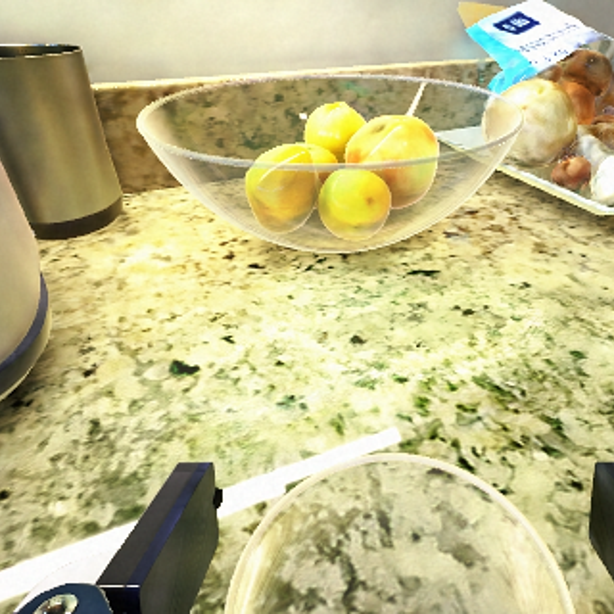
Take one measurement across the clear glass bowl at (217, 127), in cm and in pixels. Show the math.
Physical size ~ 21.7 cm
Edges: (163, 163), (500, 163)
Size in pixels = 500 - 163 = 337 px
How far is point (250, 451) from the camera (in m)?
0.233
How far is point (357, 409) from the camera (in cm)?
25.6
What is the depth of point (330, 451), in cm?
23.3
